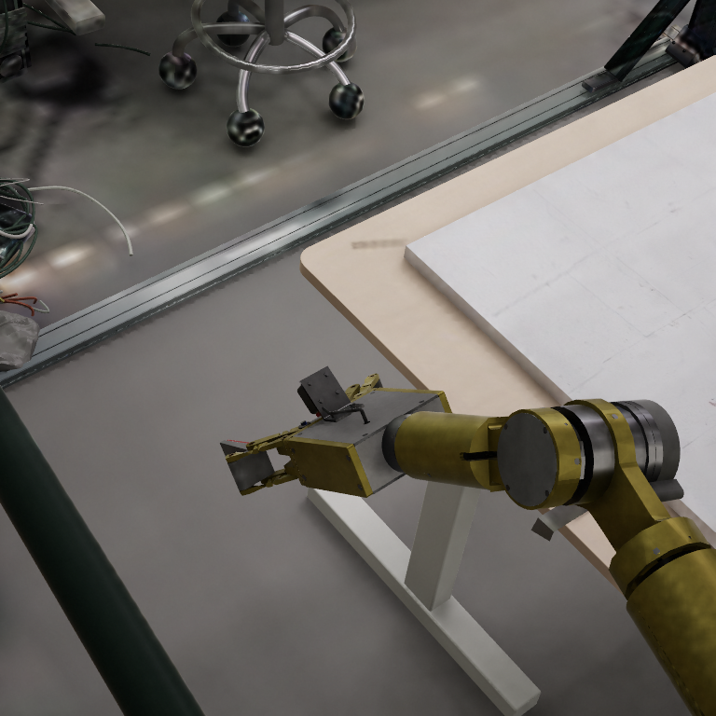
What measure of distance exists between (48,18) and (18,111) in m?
0.269

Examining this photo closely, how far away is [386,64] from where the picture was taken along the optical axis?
2.856m

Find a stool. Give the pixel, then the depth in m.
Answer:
(244, 122), 2.577 m

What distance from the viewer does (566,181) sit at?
5.523ft

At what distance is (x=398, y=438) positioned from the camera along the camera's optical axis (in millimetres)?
943

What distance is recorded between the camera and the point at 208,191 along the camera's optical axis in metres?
2.538

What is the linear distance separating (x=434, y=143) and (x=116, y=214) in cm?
65.3

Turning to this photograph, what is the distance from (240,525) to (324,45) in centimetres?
117.2

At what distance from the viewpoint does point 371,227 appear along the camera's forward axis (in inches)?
63.84

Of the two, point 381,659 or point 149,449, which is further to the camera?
point 149,449

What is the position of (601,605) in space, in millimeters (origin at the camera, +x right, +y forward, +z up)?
(360, 2022, -366)

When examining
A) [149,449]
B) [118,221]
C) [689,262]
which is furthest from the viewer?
[118,221]

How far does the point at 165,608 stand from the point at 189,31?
1.221 meters

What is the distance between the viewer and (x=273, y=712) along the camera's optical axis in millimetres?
1854

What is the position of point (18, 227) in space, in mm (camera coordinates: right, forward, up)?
(-585, 2356, 225)

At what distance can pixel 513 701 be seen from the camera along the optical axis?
73.28 inches

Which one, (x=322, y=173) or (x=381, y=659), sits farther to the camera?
(x=322, y=173)

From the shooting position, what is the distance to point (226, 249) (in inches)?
94.93
